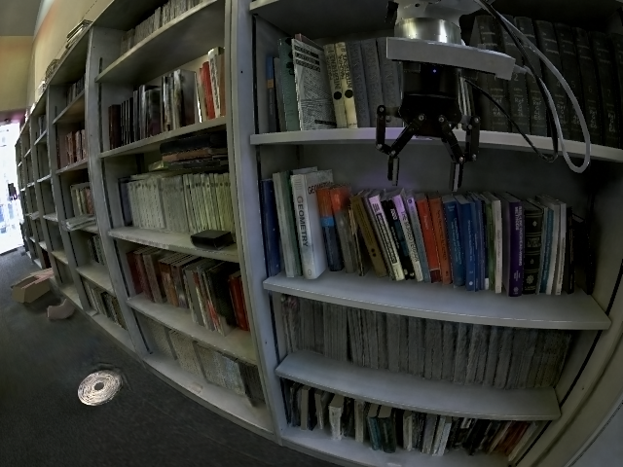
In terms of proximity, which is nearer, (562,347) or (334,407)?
(562,347)

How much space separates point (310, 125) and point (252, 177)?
197 millimetres

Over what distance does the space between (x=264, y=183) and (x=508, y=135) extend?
58.3cm

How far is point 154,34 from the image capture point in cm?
71.4

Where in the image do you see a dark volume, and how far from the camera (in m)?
(611, 132), 0.336 m

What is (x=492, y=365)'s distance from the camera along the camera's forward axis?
65.6 centimetres

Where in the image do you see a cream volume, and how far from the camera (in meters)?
[351,107], 0.664 meters

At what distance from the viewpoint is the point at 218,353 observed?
3.758ft

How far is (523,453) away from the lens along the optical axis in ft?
1.939

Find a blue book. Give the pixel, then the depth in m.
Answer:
(450, 216), 0.633 m

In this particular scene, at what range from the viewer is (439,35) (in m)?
0.244

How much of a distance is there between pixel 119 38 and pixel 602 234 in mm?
2179

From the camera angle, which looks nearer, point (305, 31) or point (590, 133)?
point (590, 133)

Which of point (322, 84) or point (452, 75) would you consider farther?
point (322, 84)

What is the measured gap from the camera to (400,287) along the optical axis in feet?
2.305

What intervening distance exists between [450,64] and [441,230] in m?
0.502

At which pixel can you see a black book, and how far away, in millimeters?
(215, 243), 835 millimeters

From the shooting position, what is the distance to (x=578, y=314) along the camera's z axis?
17.38 inches

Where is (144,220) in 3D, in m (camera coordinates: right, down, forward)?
(-0.808, -0.064, 1.200)

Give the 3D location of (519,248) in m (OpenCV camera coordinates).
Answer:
(0.495, 0.036, 0.544)

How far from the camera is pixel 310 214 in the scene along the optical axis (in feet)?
2.412
